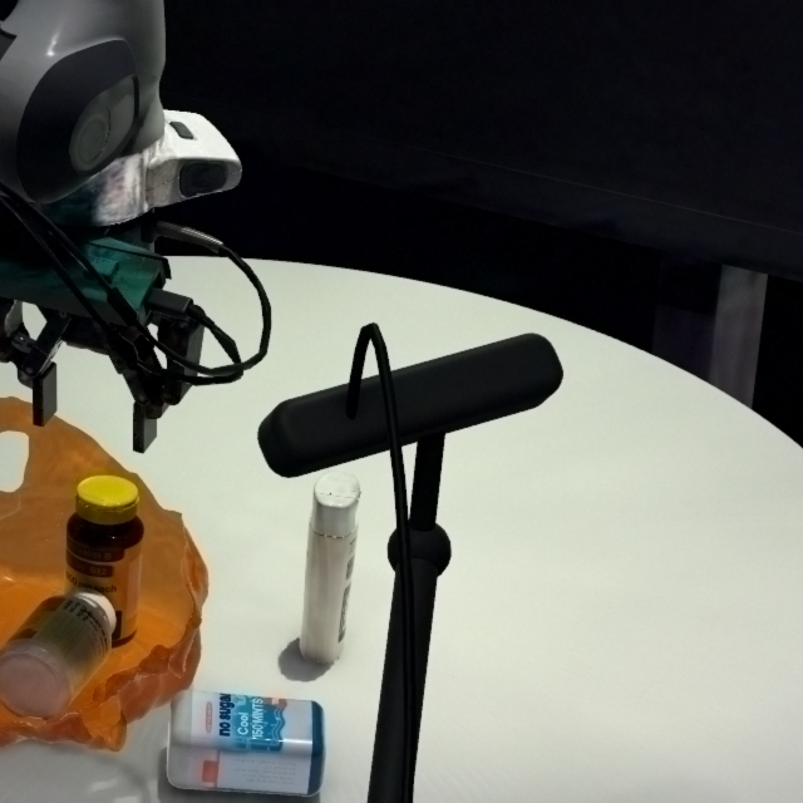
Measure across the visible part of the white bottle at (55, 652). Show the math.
Physical span ≈ 8.7 cm
Opposite edges: (6, 709), (95, 608)
Span in the image = sqrt((95 - 6)^2 + (709 - 608)^2) = 135 px
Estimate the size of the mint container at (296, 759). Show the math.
Physical span ≈ 9.6 cm
Opposite edges: (168, 737), (325, 747)
Span in the image = sqrt((325 - 168)^2 + (747 - 737)^2) = 157 px
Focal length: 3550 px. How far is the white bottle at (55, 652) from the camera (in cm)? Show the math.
Depth = focal length * physical span / span in the image = 3550 * 8.7 / 135 = 228.8 cm
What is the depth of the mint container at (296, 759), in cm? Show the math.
Depth = focal length * physical span / span in the image = 3550 * 9.6 / 157 = 217.1 cm
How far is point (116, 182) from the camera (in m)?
2.095
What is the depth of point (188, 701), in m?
2.184
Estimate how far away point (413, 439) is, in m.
1.814
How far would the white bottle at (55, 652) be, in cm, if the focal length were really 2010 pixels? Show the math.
Depth = focal length * physical span / span in the image = 2010 * 8.7 / 135 = 129.5 cm
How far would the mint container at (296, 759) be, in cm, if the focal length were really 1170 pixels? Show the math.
Depth = focal length * physical span / span in the image = 1170 * 9.6 / 157 = 71.5 cm
